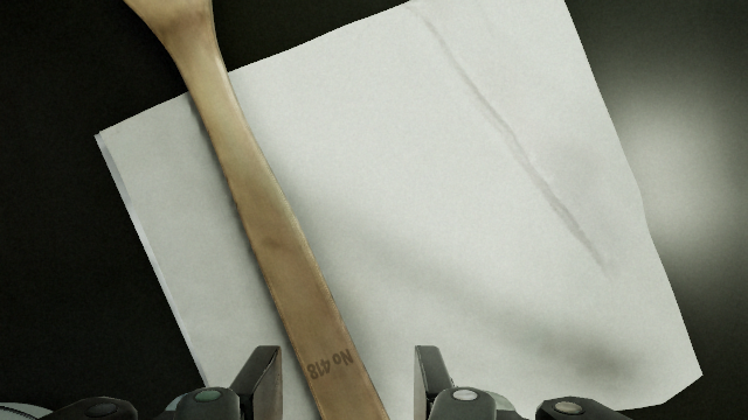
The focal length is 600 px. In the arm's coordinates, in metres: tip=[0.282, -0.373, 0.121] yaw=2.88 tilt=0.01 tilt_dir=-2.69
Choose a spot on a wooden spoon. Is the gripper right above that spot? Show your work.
Wooden spoon: at (194, 56)
Spot straight below the gripper: (352, 334)
Error right in the picture ≈ -0.052 m
Error up in the picture ≈ 0.096 m
Picture right, in the arm's axes = (cos(yaw), sin(yaw)) = (cos(2.88), sin(2.88)) = (-0.966, 0.259)
Picture up, in the arm's axes = (-sin(yaw), cos(yaw)) = (-0.259, -0.966)
Move = error right × picture right + error up × picture up = -0.052 × (-0.966, 0.259) + 0.096 × (-0.259, -0.966) = (0.025, -0.106) m
New position = tip + move = (0.282, -0.373) + (0.025, -0.106) = (0.307, -0.479) m
Distance to move = √(0.025² + (-0.106)²) = 0.109 m
Lined up (within 0.02 m)? 0.109 ≥ 0.02, so no
